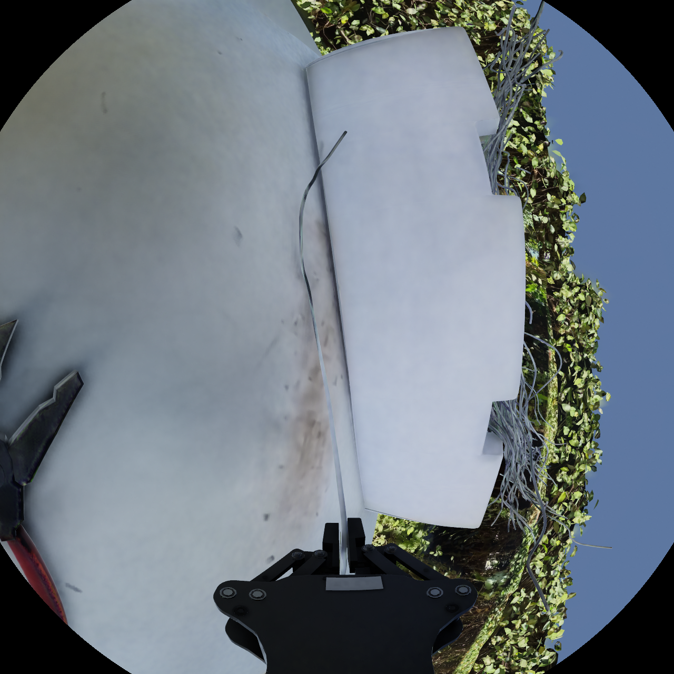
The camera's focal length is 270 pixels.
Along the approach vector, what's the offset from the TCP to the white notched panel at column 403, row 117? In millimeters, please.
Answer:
48
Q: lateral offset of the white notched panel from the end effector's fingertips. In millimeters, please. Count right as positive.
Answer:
63
